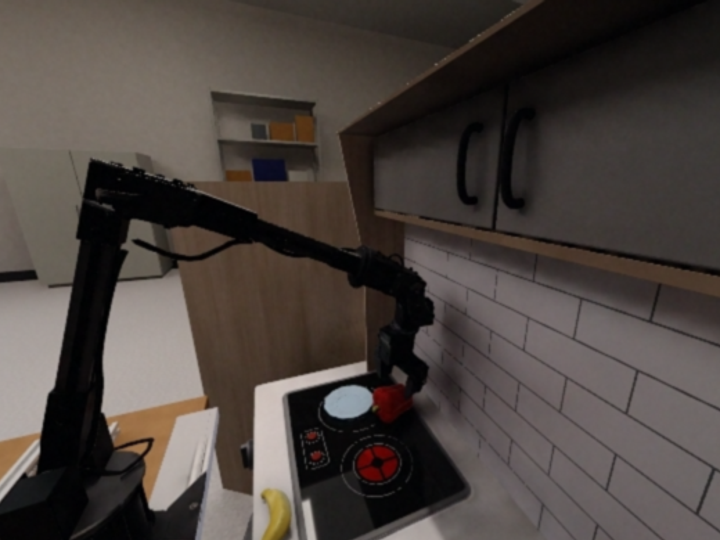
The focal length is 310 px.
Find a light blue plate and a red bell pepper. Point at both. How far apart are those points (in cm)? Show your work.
Light blue plate: pixel (355, 400), depth ≈ 50.3 cm
Red bell pepper: pixel (389, 406), depth ≈ 44.3 cm
Gap across the image ≈ 6.0 cm
Depth gap = 50.3 - 44.3 = 6.0 cm
Distance = √(gap across the image² + depth gap²) = √(6.0² + 6.0²) = 8.5 cm
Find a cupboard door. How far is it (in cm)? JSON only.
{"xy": [443, 182], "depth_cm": 31.2}
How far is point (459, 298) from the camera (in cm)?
41.0
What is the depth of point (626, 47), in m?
0.152
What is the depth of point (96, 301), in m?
0.248
